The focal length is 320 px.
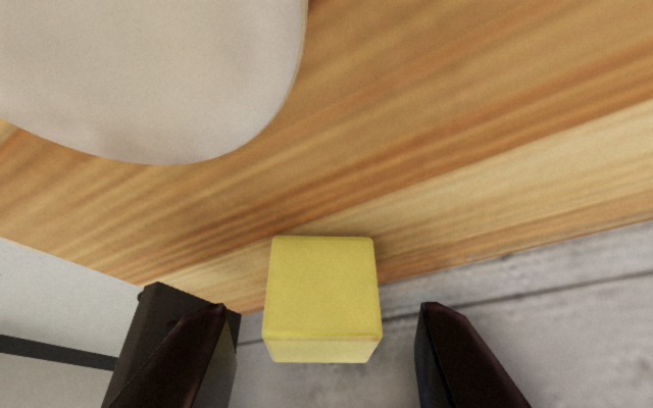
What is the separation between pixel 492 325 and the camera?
0.097 meters

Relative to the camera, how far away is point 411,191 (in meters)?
0.080

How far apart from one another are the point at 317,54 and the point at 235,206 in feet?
0.154

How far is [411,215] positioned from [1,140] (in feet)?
0.312

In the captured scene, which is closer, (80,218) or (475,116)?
(475,116)

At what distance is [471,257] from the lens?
108mm

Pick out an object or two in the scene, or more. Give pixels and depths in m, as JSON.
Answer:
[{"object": "yellow block", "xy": [302, 302], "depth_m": 0.082}]

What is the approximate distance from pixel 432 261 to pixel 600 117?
2.46 inches

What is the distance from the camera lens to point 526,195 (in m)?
0.081

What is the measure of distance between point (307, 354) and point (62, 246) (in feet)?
0.276

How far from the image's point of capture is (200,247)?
0.335 feet

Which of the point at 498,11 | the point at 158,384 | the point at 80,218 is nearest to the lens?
the point at 498,11

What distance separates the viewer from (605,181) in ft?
0.253

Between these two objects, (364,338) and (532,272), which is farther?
(532,272)

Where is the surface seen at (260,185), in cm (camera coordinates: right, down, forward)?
(-1.6, -0.5, 7.8)

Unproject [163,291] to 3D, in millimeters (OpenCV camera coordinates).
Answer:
(-63, 34, 123)

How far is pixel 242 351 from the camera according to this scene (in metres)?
0.142

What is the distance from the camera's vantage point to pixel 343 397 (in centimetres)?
10.9
